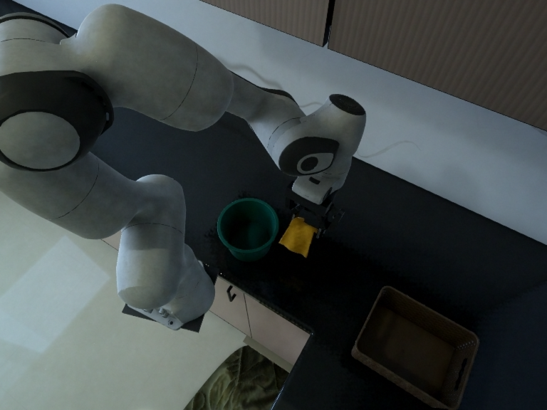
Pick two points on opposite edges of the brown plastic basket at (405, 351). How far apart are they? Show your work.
Actual span ~ 19.0 cm
Edges: (398, 386), (439, 313)
Apparent span = sqrt((439 - 398)**2 + (386 - 313)**2) = 84 px
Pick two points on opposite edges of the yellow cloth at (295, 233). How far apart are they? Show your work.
Actual span ~ 6.7 cm
Edges: (287, 228), (311, 242)
Apparent span = sqrt((311 - 287)**2 + (242 - 228)**2) = 28 px
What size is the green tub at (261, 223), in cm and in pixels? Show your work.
Actual span ~ 16.6 cm
Edges: (232, 254), (261, 200)
Apparent span = sqrt((261 - 232)**2 + (254 - 200)**2) = 61 px
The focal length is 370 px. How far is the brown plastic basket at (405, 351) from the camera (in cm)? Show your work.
Distance from the camera = focal length * actual span / apparent span = 370 * 19.0 / 84 = 83.7 cm
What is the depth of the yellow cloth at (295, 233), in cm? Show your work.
Distance from the camera = focal length * actual span / apparent span = 370 * 6.7 / 28 = 88.5 cm
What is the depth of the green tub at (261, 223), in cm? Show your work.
Distance from the camera = focal length * actual span / apparent span = 370 * 16.6 / 61 = 100.7 cm
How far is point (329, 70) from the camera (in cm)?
101.7
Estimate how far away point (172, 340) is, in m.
1.727
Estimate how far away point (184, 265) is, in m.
0.668
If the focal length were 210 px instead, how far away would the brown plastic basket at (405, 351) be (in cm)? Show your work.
Distance from the camera = focal length * actual span / apparent span = 210 * 19.0 / 84 = 47.5 cm
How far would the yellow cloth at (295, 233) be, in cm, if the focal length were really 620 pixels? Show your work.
Distance from the camera = focal length * actual span / apparent span = 620 * 6.7 / 28 = 148.4 cm
